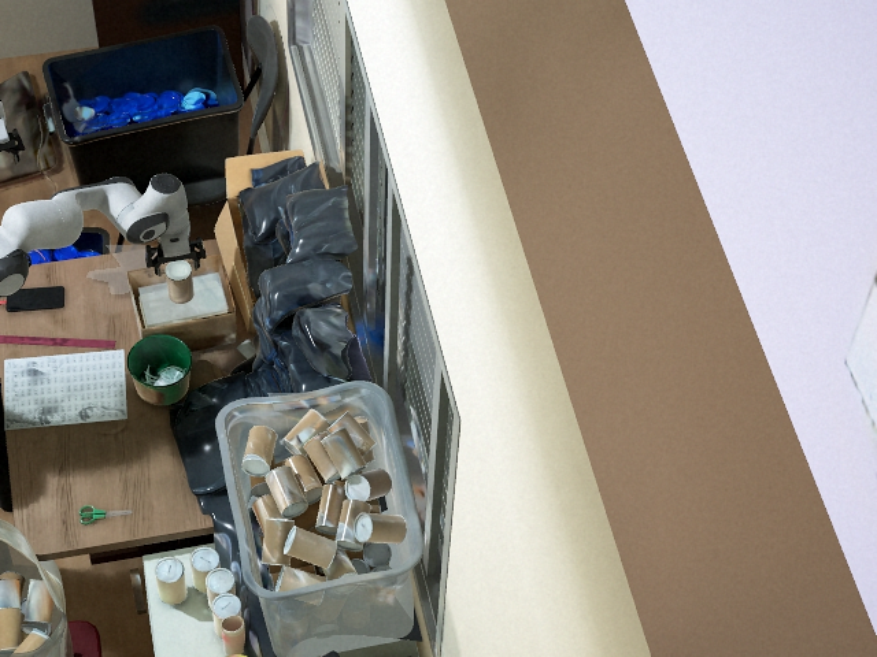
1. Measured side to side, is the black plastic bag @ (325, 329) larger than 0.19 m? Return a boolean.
False
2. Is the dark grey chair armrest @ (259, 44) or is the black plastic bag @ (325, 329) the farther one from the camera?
The dark grey chair armrest is further.
